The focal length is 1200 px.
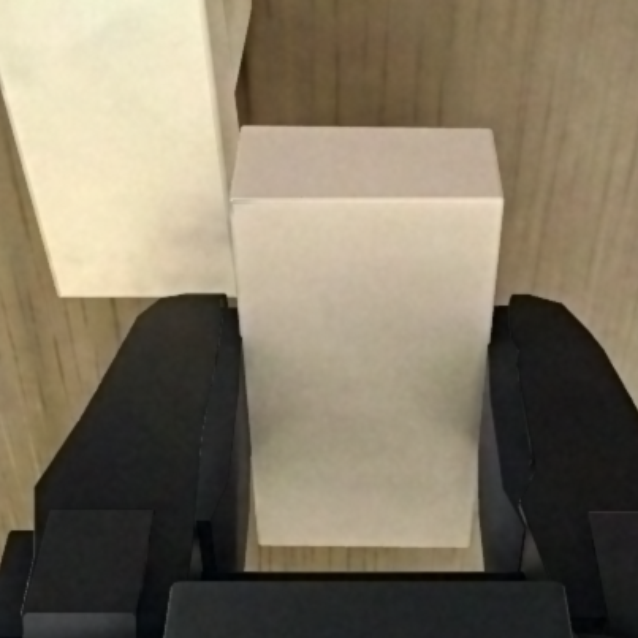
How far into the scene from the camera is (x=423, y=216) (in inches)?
5.10

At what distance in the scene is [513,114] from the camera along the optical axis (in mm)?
216

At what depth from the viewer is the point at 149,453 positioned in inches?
4.98

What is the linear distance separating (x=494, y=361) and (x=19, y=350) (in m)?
0.151

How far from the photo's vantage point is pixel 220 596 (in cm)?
8.5

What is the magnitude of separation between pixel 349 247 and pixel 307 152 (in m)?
0.012

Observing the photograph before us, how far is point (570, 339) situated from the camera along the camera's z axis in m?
0.143

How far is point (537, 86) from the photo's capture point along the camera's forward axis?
0.212 meters

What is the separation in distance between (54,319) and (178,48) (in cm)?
11.0

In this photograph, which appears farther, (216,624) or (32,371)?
(32,371)

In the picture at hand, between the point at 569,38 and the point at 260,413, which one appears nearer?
the point at 260,413

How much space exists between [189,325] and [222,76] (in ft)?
0.142

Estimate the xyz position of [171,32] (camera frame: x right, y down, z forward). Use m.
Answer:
(-0.020, -0.038, 0.159)

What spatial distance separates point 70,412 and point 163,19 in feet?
0.454

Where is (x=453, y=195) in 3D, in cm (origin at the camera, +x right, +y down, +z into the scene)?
(1.5, -1.3, 12.9)

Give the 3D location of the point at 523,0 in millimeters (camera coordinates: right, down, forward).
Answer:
(35, -54, 200)

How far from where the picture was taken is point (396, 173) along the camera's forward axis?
5.19 inches

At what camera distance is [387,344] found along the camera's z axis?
0.143 meters

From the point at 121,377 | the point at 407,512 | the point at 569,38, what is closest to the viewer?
the point at 121,377

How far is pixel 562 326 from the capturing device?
5.73 inches

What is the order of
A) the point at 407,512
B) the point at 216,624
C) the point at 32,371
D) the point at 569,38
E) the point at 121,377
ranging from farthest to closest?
the point at 32,371 > the point at 569,38 > the point at 407,512 > the point at 121,377 > the point at 216,624

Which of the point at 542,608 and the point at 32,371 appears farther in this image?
the point at 32,371

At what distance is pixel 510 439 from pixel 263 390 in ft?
0.110
